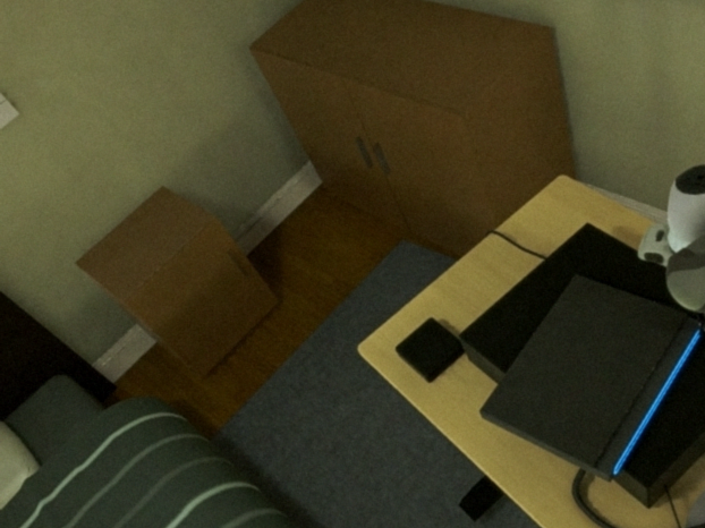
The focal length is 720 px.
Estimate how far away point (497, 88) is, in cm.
220.5
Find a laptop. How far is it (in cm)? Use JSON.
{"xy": [611, 356], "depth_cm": 128.5}
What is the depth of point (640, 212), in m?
2.69
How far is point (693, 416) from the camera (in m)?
1.21
